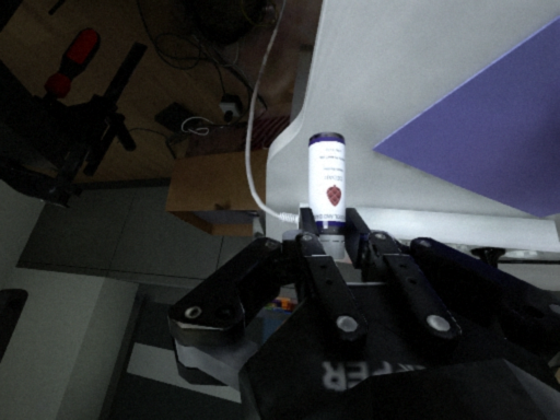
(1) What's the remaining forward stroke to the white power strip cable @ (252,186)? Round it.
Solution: 0.24 m along the approach axis.
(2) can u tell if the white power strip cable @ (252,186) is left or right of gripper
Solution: Left, I think.
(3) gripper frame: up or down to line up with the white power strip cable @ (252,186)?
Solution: You'd move down.
